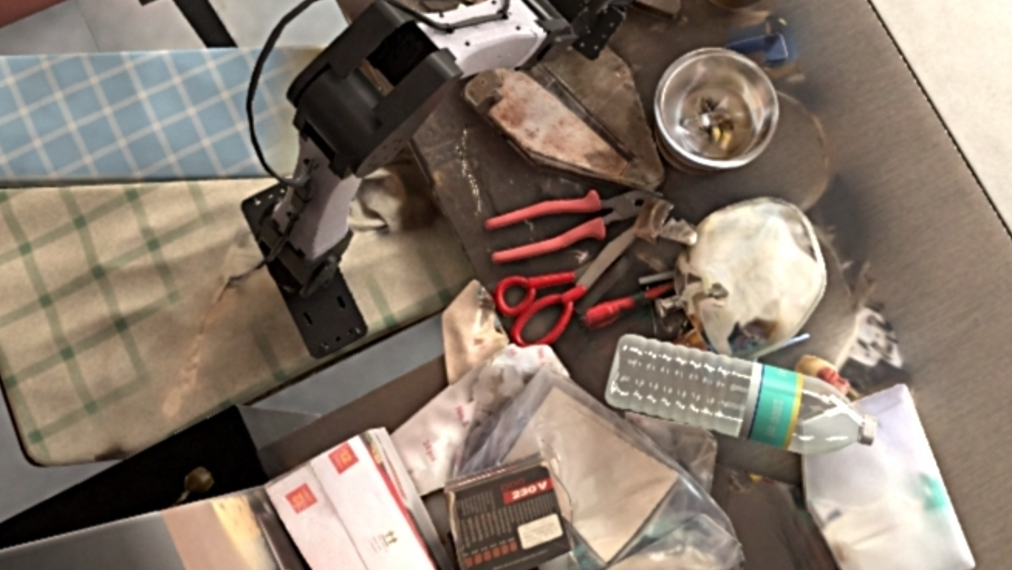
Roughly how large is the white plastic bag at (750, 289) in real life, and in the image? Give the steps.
Real size ≈ 17.5 cm
Edges: (745, 199), (755, 357)
Size in pixels = √((755 - 745)² + (357 - 199)²) = 158 px
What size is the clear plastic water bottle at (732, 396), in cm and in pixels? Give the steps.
Real size ≈ 26.8 cm
Edges: (613, 366), (863, 429)
Size in pixels = √((863 - 613)² + (429 - 366)²) = 258 px
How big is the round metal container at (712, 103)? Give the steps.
Real size ≈ 13.8 cm
Edges: (654, 111), (778, 111)
Size in pixels = 778 - 654 = 124 px
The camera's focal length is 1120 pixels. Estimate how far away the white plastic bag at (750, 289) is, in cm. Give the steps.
Distance = focal length · real size / size in pixels = 1120 · 17.5 / 158 = 124.1 cm
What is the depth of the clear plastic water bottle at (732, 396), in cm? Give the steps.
Distance = focal length · real size / size in pixels = 1120 · 26.8 / 258 = 116.3 cm
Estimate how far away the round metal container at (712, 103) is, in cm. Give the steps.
Distance = focal length · real size / size in pixels = 1120 · 13.8 / 124 = 124.6 cm
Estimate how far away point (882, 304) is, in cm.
130.6
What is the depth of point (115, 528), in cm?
70.1
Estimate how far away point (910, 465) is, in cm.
121.9
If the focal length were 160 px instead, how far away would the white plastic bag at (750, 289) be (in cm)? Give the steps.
Distance = focal length · real size / size in pixels = 160 · 17.5 / 158 = 17.7 cm
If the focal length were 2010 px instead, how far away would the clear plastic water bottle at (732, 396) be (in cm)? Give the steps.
Distance = focal length · real size / size in pixels = 2010 · 26.8 / 258 = 208.8 cm
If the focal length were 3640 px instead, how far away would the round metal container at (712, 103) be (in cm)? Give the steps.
Distance = focal length · real size / size in pixels = 3640 · 13.8 / 124 = 405.1 cm
